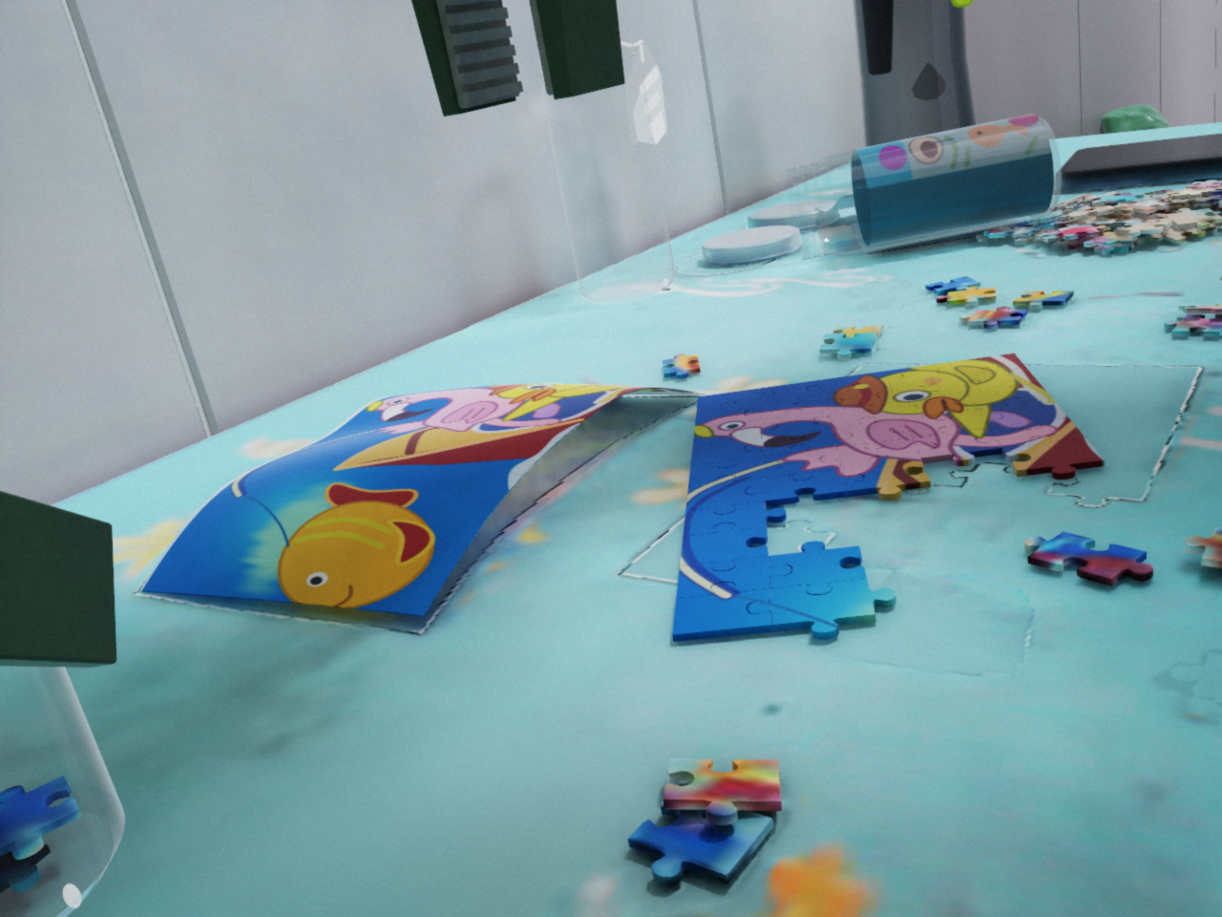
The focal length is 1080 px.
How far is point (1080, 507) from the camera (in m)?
0.24
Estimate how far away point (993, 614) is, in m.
0.21
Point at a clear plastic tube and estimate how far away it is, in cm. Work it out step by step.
Position in the image: (602, 155)
Endpoints: (558, 178), (656, 159)
Apparent size = sqrt((656 - 558)**2 + (178 - 159)**2) = 100 px
Physical size ~ 4.7 cm
Depth = focal length * physical size / apparent size = 1080 * 4.7 / 100 = 50.8 cm
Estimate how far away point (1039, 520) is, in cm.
24.1
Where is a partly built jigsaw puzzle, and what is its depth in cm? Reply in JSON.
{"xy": [728, 592], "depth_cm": 23.0}
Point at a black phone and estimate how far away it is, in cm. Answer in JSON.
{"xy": [1110, 173], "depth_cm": 56.0}
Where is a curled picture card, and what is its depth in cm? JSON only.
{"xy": [315, 508], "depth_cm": 28.8}
